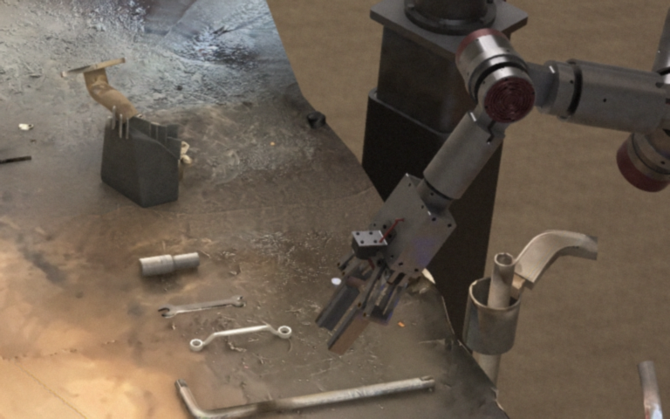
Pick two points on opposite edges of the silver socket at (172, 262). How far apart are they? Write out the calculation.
Real size ≈ 7.8 cm
Edge pixels: (138, 268), (199, 259)
Size in pixels = √((199 − 138)² + (268 − 259)²) = 62 px
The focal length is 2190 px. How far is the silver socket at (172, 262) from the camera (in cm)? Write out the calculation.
Depth = focal length × real size ÷ size in pixels = 2190 × 7.8 ÷ 62 = 275.5 cm
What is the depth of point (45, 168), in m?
2.93
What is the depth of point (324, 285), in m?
2.78
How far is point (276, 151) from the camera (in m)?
3.01
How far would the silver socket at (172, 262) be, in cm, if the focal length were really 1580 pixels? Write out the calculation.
Depth = focal length × real size ÷ size in pixels = 1580 × 7.8 ÷ 62 = 198.8 cm
